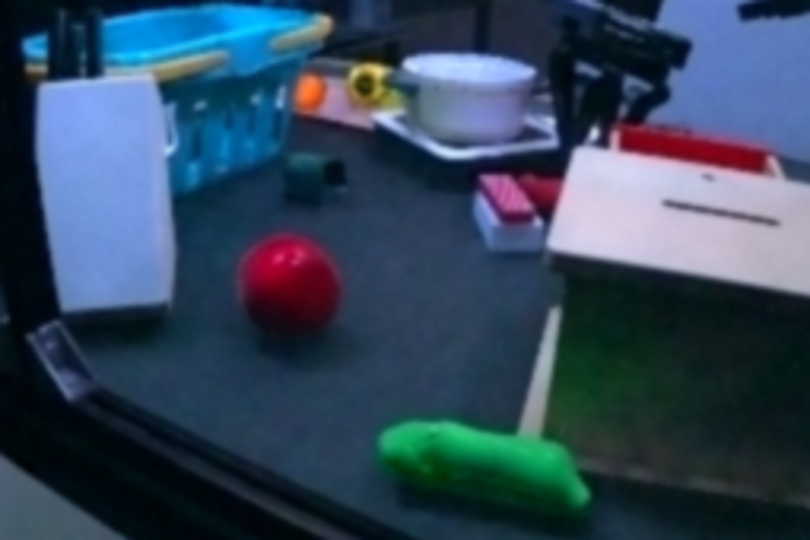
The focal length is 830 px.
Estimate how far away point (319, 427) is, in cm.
39.3
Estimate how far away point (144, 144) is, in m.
0.45
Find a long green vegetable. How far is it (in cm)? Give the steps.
Pixel: (439, 455)
Endpoints: (381, 432), (580, 479)
Size in the image = √((580 − 381)² + (479 − 432)²) = 204 px
True size ≈ 8.6 cm
Distance = focal length × true size ÷ size in the image = 830 × 8.6 ÷ 204 = 35.0 cm
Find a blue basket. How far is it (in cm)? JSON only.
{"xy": [268, 42], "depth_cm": 61.5}
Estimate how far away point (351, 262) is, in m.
0.55
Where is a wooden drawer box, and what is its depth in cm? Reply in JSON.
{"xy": [760, 341], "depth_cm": 30.8}
